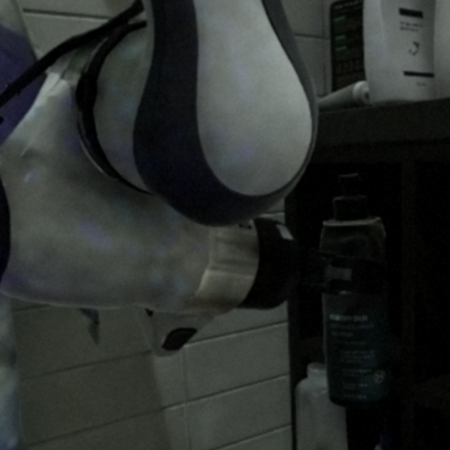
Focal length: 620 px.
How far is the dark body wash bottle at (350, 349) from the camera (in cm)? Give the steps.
Real size ≈ 6.3 cm
Edge pixels: (325, 351), (390, 348)
Size in the image = √((390 - 325)² + (351 - 348)²) = 65 px
Depth = focal length · real size / size in the image = 620 · 6.3 / 65 = 60.1 cm
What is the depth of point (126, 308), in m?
0.698
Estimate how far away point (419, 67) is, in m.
0.635
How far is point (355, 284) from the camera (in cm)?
47.6
